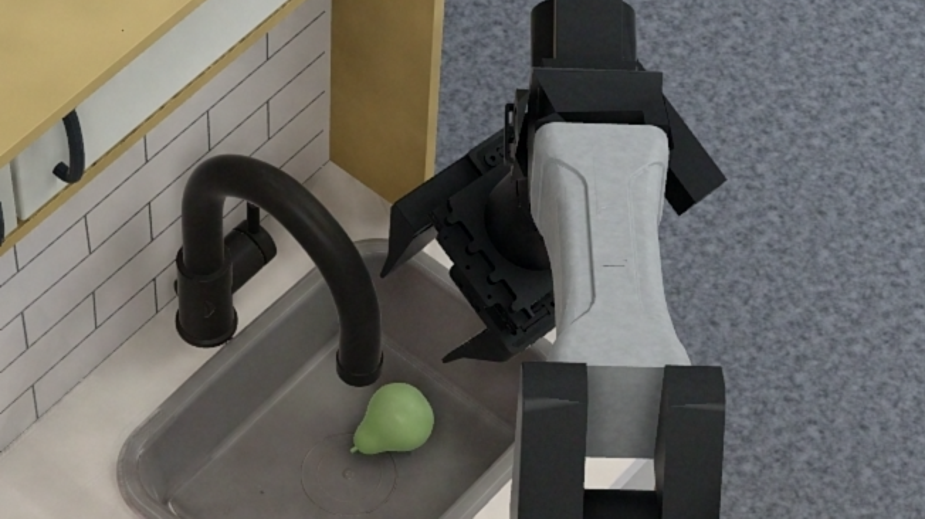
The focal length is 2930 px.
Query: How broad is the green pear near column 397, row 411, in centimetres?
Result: 4cm
